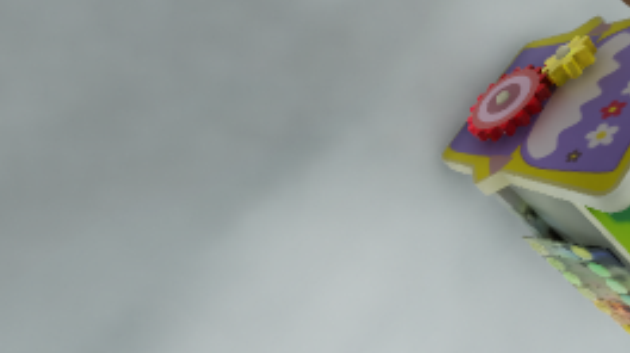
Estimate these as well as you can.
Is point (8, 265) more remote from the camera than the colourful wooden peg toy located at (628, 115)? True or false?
True.
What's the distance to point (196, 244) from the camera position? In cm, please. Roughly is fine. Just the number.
24
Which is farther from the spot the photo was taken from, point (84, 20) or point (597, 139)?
point (84, 20)
